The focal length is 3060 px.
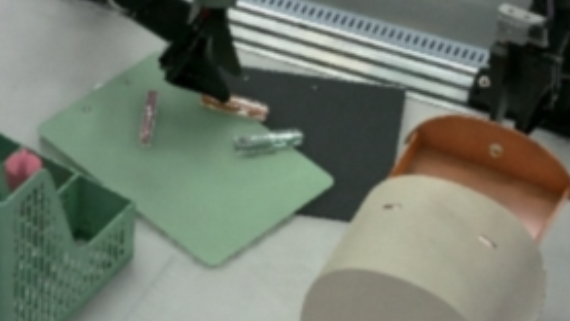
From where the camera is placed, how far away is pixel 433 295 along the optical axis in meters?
3.28

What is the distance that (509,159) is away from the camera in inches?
138.15

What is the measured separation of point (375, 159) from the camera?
3787mm

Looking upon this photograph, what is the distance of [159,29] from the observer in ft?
12.24

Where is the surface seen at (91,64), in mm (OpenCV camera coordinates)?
(-246, -122, 3895)

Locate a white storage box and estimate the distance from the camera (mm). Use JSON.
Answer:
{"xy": [472, 268], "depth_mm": 3320}

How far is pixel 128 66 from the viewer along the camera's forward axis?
389.6cm

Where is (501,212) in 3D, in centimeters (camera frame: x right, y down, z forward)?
(23.9, 5.8, 338.1)

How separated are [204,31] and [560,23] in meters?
0.45

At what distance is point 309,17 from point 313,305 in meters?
0.71

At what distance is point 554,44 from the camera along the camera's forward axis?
3.51 metres

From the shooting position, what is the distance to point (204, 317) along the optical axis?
3581 millimetres

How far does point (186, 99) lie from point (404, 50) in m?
0.31

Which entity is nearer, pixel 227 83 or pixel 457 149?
pixel 457 149

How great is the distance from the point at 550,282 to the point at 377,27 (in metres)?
0.51

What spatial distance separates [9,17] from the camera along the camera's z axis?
395.2 centimetres
